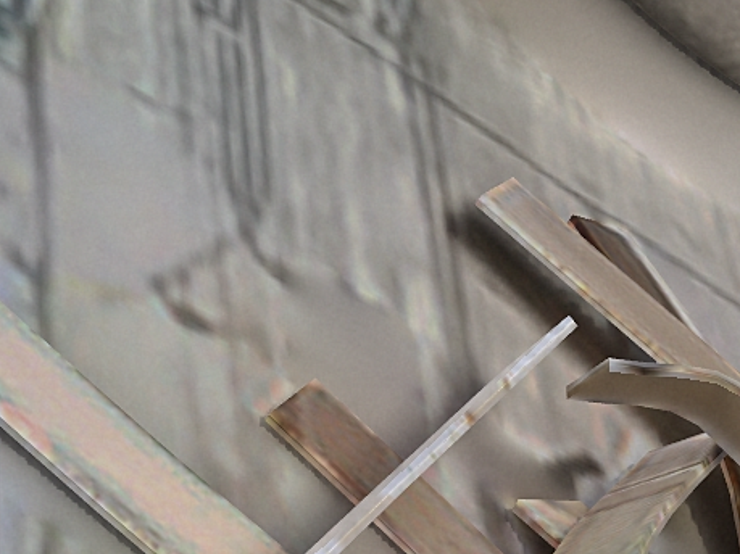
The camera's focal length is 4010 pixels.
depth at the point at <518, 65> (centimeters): 60.7
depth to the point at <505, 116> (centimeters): 59.2
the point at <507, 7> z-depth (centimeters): 61.9
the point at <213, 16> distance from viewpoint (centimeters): 56.1
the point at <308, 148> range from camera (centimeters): 55.0
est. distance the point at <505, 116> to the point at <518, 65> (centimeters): 1.7
